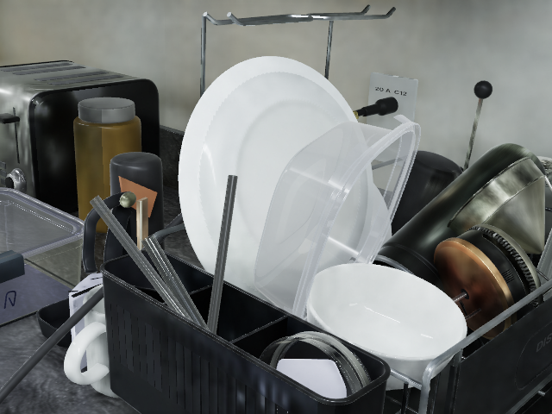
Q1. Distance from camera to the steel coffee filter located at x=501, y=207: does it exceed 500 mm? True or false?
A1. true

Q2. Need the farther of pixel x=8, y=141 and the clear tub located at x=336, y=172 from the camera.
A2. Comparing how far pixel x=8, y=141 and the clear tub located at x=336, y=172 are from the camera, the farther is pixel x=8, y=141.

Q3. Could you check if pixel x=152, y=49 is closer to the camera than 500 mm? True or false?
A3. false

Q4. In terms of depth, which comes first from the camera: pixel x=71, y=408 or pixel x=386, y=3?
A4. Looking at pixel x=71, y=408 and pixel x=386, y=3, the camera sits closer to pixel x=71, y=408.

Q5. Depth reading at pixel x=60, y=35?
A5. The distance between the lens and pixel x=60, y=35 is 1390 mm.

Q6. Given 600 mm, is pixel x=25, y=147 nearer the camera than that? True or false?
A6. false

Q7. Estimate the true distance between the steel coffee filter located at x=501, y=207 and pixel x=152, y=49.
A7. A string stretched from the steel coffee filter located at x=501, y=207 to pixel x=152, y=49 would measure 763 mm.

